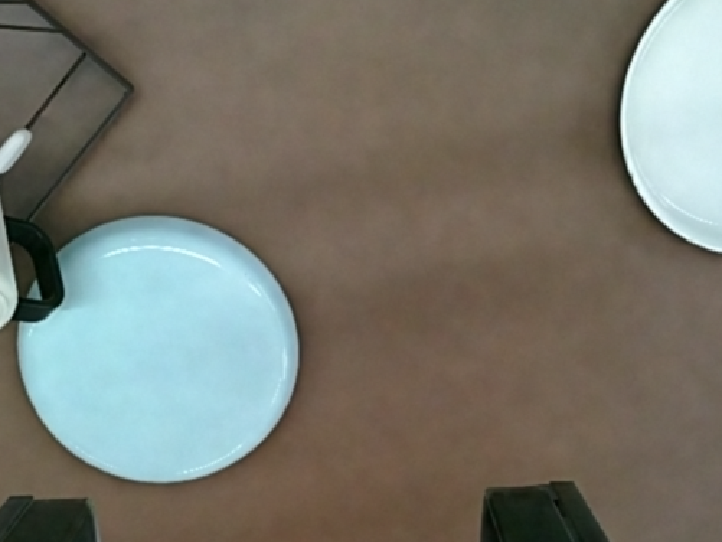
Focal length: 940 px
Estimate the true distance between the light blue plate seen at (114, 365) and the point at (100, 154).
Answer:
5.2 inches.
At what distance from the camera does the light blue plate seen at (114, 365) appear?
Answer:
23.3 inches.
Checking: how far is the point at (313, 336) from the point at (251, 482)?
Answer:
4.5 inches.
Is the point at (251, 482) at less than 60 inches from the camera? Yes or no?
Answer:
Yes.
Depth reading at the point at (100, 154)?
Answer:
22.9 inches.
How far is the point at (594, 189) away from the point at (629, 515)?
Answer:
9.3 inches.
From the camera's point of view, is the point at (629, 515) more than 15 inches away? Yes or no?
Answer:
Yes.
